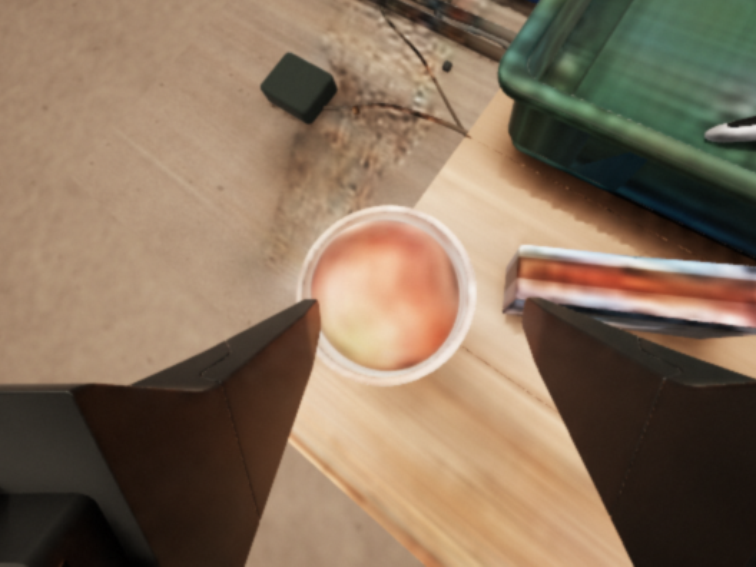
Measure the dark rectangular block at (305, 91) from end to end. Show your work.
Actual size ~ 16.3 cm
Endpoints: (272, 71), (327, 104)
Size in the image = sqrt((327 - 272)**2 + (104 - 71)**2) = 64 px
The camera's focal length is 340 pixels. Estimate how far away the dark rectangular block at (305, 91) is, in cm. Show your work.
Distance = focal length * actual size / size in the image = 340 * 16.3 / 64 = 86.6 cm
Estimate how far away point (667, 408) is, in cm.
5.7
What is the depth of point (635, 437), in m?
0.065
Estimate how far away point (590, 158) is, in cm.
24.4
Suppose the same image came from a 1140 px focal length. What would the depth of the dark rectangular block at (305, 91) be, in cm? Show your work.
Distance = focal length * actual size / size in the image = 1140 * 16.3 / 64 = 290.3 cm
